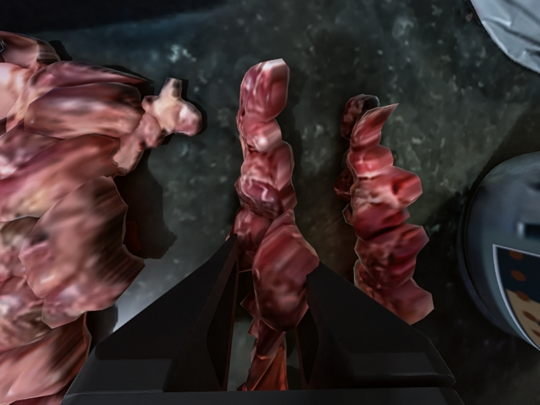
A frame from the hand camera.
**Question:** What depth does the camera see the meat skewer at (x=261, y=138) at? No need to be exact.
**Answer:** 9cm

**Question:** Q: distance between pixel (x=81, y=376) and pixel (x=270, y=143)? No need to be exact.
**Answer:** 9cm

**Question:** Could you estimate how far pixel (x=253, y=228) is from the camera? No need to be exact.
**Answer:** 11cm

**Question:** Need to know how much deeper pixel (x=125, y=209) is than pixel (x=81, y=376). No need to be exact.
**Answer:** 6cm

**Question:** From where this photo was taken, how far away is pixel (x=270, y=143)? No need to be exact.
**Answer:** 9cm

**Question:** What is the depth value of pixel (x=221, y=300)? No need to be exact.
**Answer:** 9cm

